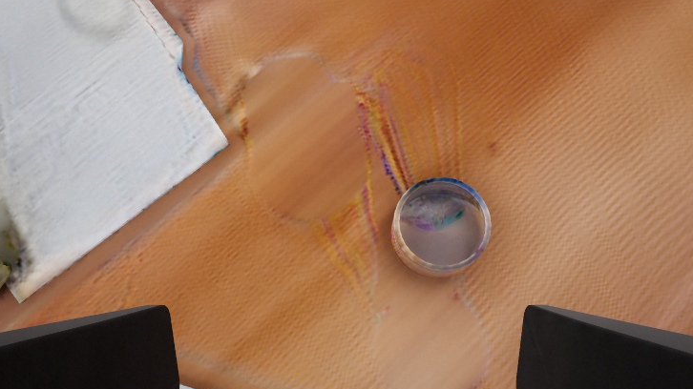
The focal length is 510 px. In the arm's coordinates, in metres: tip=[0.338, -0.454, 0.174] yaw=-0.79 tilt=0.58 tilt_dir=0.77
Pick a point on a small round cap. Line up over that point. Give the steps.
Small round cap: at (430, 218)
Where the gripper would land: (353, 353)
Offset right in the picture ≈ 0.022 m
Offset up in the picture ≈ 0.039 m
Picture right, in the arm's axes = (cos(yaw), sin(yaw)) = (cos(-0.79), sin(-0.79)) = (0.704, -0.710)
Picture up, in the arm's axes = (-sin(yaw), cos(yaw)) = (0.710, 0.704)
Move = offset right · picture right + offset up · picture up = 0.022 · (0.704, -0.710) + 0.039 · (0.710, 0.704) = (0.043, 0.012) m
Target = tip + move = (0.338, -0.454) + (0.043, 0.012) = (0.381, -0.442) m
Length of the move = √(0.043² + 0.012²) = 0.045 m
Lined up to begin with (within 0.02 m)? 0.045 ≥ 0.02, so no
